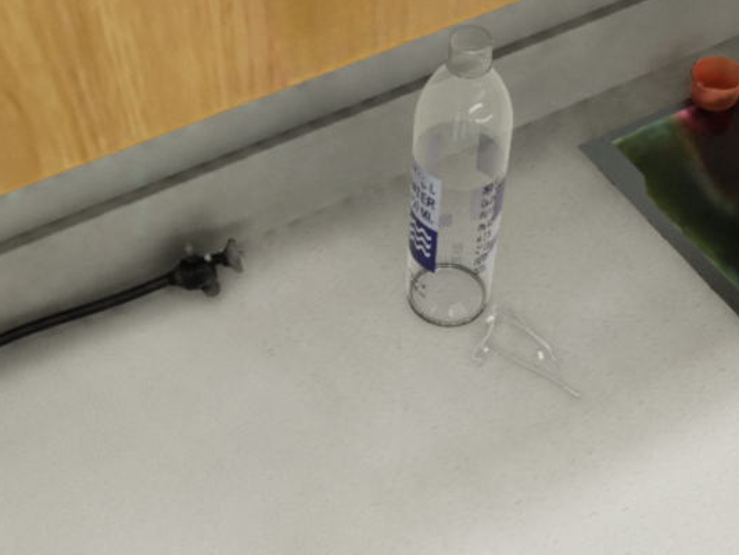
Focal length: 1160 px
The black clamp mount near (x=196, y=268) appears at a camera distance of 100.7 cm.
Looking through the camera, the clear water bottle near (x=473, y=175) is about 85.9 cm away.
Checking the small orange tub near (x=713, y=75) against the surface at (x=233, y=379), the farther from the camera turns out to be the small orange tub near (x=713, y=75).
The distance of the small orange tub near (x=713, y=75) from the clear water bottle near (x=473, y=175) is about 45.1 cm.
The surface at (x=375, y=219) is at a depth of 108.8 cm.
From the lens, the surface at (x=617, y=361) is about 99.0 cm away.
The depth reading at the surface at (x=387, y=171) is 110.9 cm.
